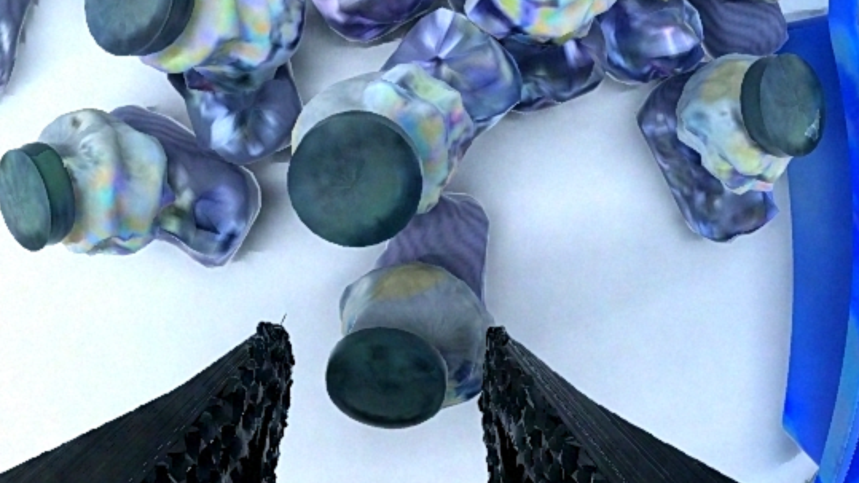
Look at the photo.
If the gripper were to line up with the spot at (x=813, y=193), would it shift left or right?
=> To bring the tool in line with the spot at (x=813, y=193), nudge it right.
Which is nearer the gripper, the spot at (x=43, y=113) or the spot at (x=805, y=128)?
=> Weighing the spot at (x=805, y=128) against the spot at (x=43, y=113), the one closer to the hand is the spot at (x=805, y=128).
Along the approach axis only, how far from the fingertips to the spot at (x=813, y=193)? No need to be exact.
=> For the fingertips to be even with the spot at (x=813, y=193), the arm must advance 0.06 meters.
Which way, up or down in its own camera frame, should the end effector shift to point directly at the spot at (x=813, y=193)?
=> To point straight at the spot at (x=813, y=193), the robot's hand shifts in its camera picture up.
